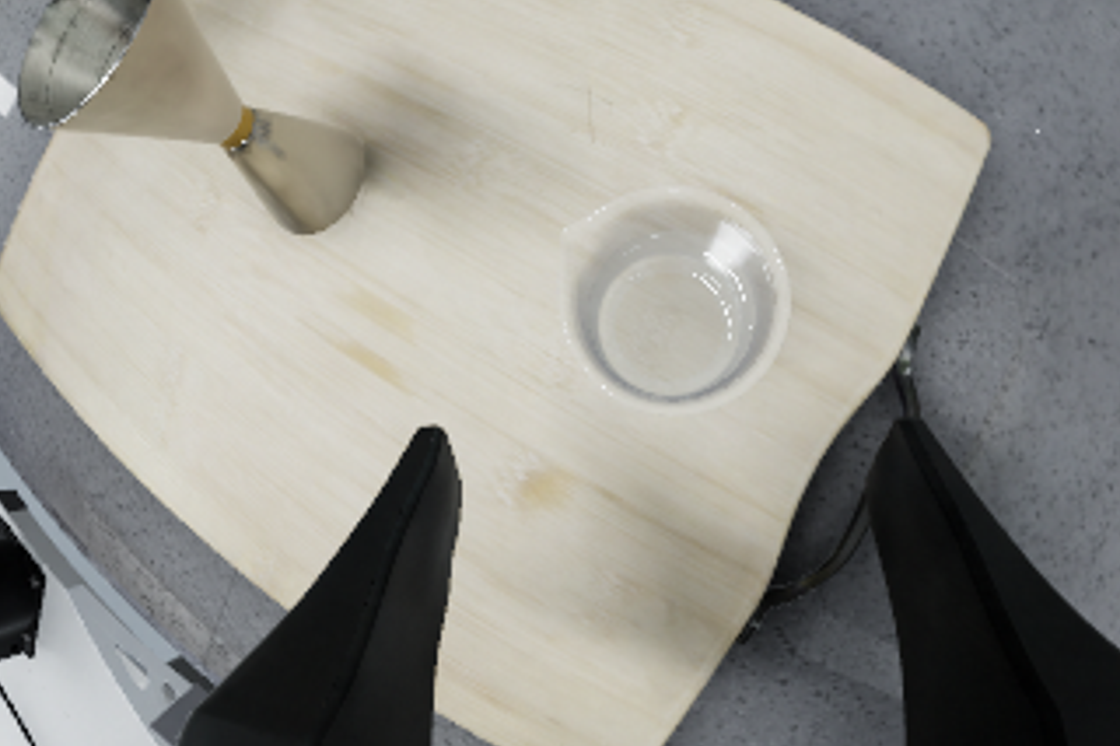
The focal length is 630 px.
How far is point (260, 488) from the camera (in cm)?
18.7
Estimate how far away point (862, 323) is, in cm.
19.0
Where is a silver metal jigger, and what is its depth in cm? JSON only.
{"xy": [302, 173], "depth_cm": 16.8}
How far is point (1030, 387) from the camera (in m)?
0.207
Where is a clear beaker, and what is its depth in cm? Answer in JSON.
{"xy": [705, 295], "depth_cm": 15.8}
